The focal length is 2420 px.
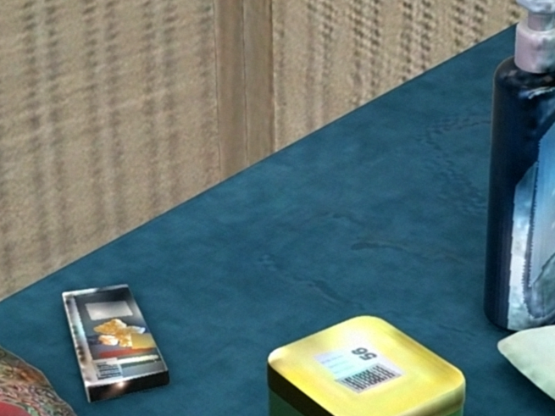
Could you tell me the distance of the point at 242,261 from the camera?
1.359 meters

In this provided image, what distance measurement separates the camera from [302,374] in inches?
45.81

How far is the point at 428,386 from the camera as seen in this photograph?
115.4 cm

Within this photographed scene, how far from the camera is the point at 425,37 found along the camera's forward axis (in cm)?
252.0

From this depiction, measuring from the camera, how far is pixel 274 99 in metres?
2.469

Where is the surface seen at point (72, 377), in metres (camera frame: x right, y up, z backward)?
(-0.107, -0.089, -1.263)

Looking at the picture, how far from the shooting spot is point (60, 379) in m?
1.262

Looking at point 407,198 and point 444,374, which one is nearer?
point 444,374

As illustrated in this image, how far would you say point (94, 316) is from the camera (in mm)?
1295

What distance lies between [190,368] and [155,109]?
1143mm

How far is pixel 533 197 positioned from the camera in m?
1.245

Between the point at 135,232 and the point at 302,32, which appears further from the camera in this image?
the point at 302,32

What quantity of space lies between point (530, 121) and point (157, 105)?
47.23 inches

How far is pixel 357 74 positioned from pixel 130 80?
0.267 metres

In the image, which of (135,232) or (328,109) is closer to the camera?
(135,232)

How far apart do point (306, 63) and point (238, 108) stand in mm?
85

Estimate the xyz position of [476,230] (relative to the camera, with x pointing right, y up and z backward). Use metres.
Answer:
(0.114, -0.013, -1.385)
